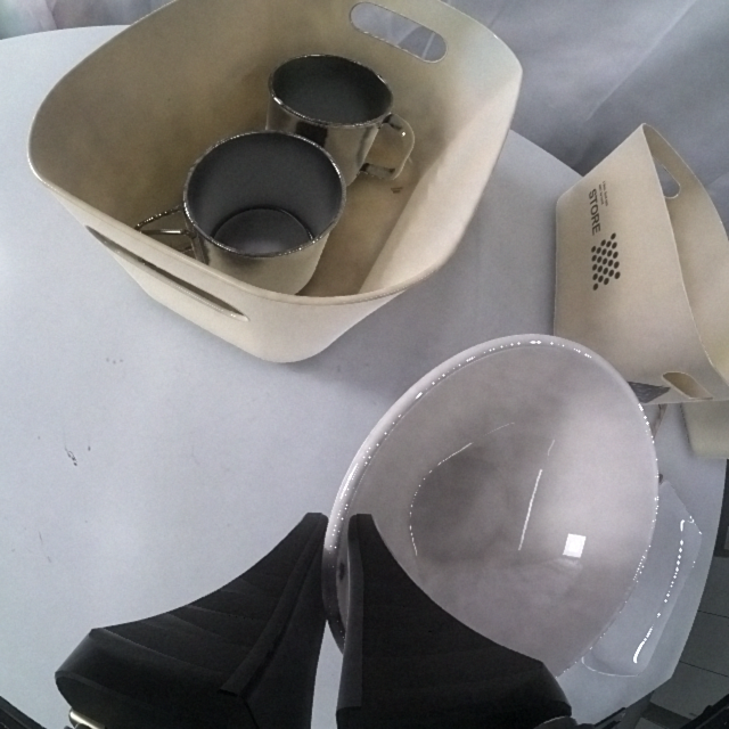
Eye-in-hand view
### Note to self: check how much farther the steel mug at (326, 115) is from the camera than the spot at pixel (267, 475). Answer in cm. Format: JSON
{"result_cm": 3.4}

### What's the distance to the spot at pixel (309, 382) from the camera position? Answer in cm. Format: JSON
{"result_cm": 23.0}

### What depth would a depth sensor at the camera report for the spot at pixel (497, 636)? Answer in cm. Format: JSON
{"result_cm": 10.0}

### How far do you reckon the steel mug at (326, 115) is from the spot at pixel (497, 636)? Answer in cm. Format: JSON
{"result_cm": 34.7}

